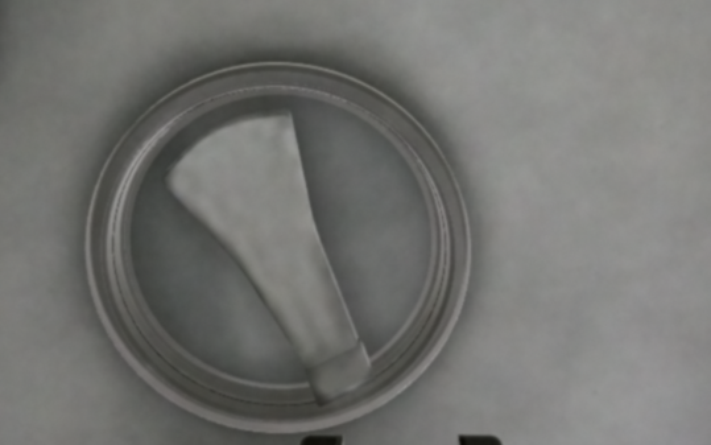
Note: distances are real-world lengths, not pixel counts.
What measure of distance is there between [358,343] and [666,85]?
10.0 cm

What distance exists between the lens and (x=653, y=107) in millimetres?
235

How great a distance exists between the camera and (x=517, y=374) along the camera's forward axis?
0.256 metres

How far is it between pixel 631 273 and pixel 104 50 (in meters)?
0.144

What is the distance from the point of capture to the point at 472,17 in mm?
228

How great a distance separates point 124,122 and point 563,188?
4.33 inches

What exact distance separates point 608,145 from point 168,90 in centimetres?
10.9

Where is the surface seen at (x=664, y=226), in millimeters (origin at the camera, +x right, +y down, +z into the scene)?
(80, 1, 244)

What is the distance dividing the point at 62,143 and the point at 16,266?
0.035 m

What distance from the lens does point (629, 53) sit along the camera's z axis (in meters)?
0.231

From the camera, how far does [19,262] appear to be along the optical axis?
24.3 centimetres

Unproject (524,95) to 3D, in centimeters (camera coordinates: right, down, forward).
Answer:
(4.2, -3.1, 23.3)

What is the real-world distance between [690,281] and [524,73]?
73mm

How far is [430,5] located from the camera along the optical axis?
0.227 meters

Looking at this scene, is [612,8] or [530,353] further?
[530,353]

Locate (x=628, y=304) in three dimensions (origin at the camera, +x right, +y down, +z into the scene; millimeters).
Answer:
(73, 22, 251)

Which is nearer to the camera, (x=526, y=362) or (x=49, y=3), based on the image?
(x=49, y=3)

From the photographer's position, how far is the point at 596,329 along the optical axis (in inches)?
9.95

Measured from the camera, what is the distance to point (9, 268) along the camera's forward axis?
0.244 meters

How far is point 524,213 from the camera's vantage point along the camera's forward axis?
0.796ft

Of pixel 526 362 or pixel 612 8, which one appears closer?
pixel 612 8
